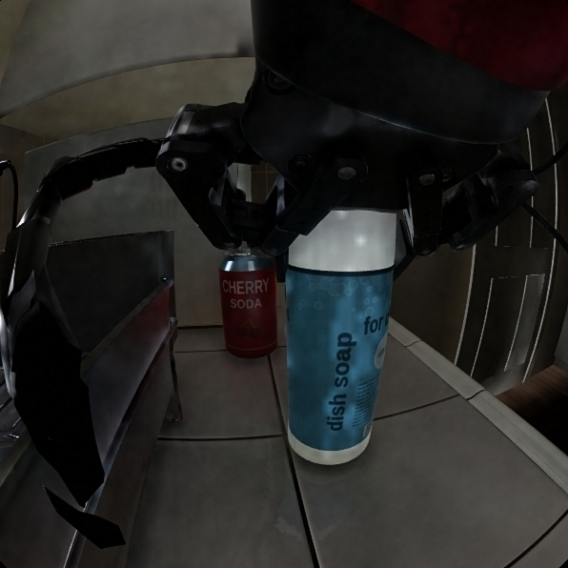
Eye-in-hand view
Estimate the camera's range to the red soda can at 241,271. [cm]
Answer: 28.0 centimeters.
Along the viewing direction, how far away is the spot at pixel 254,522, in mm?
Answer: Roughly 116 millimeters from the viewpoint.
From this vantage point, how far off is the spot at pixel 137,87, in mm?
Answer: The depth is 260 millimeters.
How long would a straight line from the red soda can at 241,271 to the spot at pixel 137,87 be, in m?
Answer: About 0.289 meters.
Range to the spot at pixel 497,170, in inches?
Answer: Looks like 2.9 inches.
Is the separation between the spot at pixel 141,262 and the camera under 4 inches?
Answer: no
